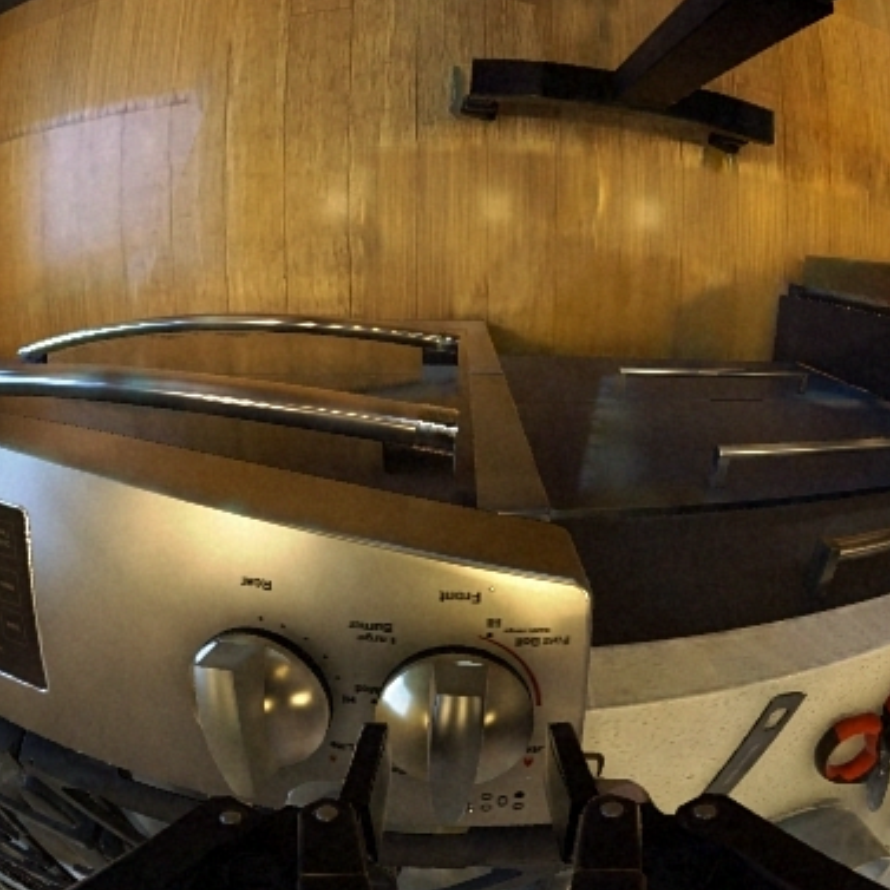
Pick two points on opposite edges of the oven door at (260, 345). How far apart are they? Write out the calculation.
Actual size ≈ 7.1 cm
Edge pixels: (260, 314), (260, 375)
Size in pixels = 375 - 314 = 61 px
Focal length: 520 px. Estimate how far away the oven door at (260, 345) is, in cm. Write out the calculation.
Depth = focal length * actual size / size in pixels = 520 * 7.1 / 61 = 60.5 cm
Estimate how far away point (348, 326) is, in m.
0.580
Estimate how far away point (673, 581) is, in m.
0.287
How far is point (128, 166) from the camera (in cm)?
95.4
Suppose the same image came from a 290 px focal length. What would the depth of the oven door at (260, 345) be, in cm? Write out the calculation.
Depth = focal length * actual size / size in pixels = 290 * 7.1 / 61 = 33.8 cm
